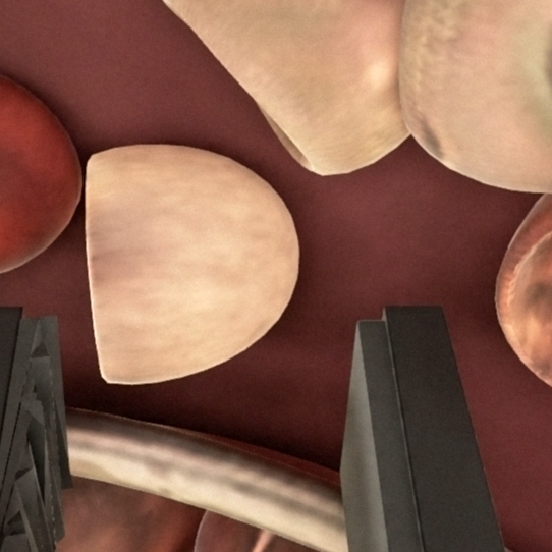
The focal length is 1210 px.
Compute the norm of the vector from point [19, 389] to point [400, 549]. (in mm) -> around 42 mm
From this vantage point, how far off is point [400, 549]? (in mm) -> around 112 mm
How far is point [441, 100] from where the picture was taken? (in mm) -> around 112 mm
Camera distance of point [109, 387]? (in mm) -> around 205 mm
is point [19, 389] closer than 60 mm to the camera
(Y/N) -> N
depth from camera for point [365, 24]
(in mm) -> around 114 mm
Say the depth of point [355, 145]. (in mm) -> around 122 mm
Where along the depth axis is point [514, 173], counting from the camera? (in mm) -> around 116 mm
